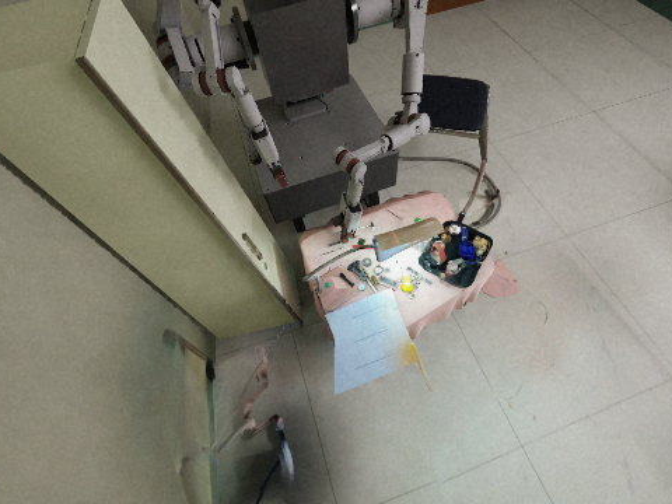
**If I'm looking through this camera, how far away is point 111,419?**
735 mm, roughly.

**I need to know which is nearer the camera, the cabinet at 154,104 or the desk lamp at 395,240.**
I'd say the cabinet.

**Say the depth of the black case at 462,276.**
Roughly 1072 mm from the viewpoint.

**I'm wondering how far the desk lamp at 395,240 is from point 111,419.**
Somewhere around 777 mm.

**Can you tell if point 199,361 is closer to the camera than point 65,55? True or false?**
False.

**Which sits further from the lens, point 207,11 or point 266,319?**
Point 266,319 lies farther out.

